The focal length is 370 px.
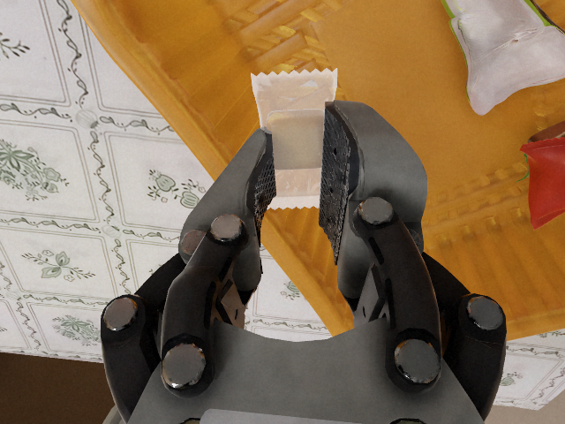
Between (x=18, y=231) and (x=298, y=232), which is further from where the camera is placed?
(x=18, y=231)

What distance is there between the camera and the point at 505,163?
0.721 feet

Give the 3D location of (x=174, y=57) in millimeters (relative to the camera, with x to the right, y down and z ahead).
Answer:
(-44, -63, 149)

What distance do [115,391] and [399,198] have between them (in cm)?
7.8

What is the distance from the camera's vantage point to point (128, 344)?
0.269 feet

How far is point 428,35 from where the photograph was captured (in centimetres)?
18.2

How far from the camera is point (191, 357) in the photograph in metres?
0.07

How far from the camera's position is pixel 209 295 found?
0.08m

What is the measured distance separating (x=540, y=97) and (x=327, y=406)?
8.13 inches

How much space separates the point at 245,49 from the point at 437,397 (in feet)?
0.59

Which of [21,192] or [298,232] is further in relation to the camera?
[21,192]

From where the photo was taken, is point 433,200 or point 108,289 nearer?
point 433,200

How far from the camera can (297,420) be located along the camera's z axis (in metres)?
0.07

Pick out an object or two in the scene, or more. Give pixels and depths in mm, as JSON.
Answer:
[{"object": "silver snack pouch", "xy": [522, 36], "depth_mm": 156}, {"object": "red snack pack", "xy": [552, 175], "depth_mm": 179}]

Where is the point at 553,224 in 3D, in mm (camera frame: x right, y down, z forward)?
(172, 8, 231)

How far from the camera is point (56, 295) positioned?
1.051ft

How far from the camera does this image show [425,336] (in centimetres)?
6.9
